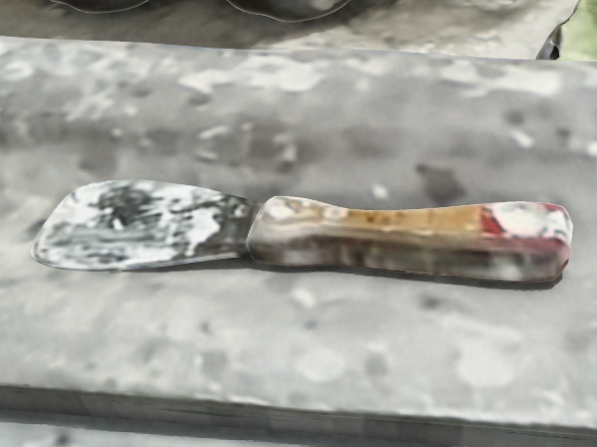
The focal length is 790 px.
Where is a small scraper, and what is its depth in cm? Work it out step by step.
Position in the image: (501, 233)
Opposite edges: (44, 223), (571, 237)
Span in the image = √((571 - 44)² + (237 - 223)²) = 527 px
Physical span ≈ 19.5 cm
Depth = focal length · physical span / span in the image = 790 · 19.5 / 527 = 29.2 cm
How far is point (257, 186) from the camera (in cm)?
31.1
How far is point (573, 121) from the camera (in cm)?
31.2
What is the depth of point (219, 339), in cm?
26.1
